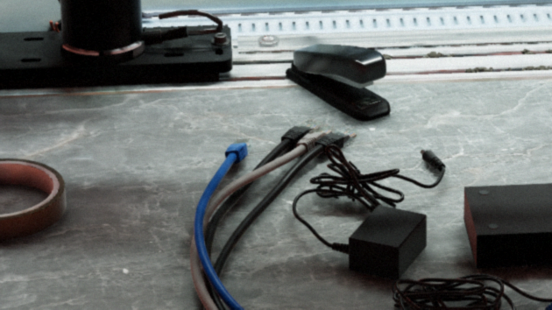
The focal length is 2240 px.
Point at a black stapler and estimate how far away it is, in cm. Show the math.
Position in the image: (350, 77)
Opposite edges: (335, 107), (345, 45)
Size in pixels = √((345 - 335)² + (107 - 45)²) = 63 px
Actual size ≈ 4.8 cm
Distance from the camera = focal length · actual size / size in pixels = 2240 · 4.8 / 63 = 170.7 cm
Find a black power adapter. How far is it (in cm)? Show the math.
Position in the image: (384, 250)
Opposite edges: (353, 271), (423, 213)
Size in pixels = √((423 - 353)² + (271 - 213)²) = 91 px
Actual size ≈ 6.1 cm
Distance from the camera = focal length · actual size / size in pixels = 2240 · 6.1 / 91 = 150.2 cm
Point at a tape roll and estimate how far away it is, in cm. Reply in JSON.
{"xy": [14, 172], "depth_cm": 157.5}
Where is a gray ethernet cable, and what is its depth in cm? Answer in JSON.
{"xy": [263, 170], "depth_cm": 155.7}
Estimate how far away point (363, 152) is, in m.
1.618
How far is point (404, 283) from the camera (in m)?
1.394
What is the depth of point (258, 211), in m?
1.529
